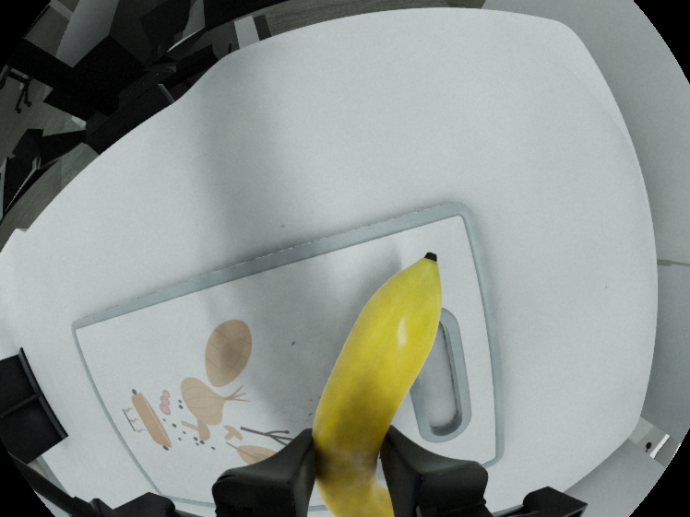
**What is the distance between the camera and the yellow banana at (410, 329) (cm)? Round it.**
The depth is 9 cm.

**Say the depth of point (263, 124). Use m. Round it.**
I'd say 0.16 m.

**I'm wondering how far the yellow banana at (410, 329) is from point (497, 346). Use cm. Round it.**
Roughly 11 cm in a straight line.

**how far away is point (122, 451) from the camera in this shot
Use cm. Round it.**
It's 18 cm away.

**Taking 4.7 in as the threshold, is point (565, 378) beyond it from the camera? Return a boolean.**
true

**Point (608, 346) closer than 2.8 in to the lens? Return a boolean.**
false

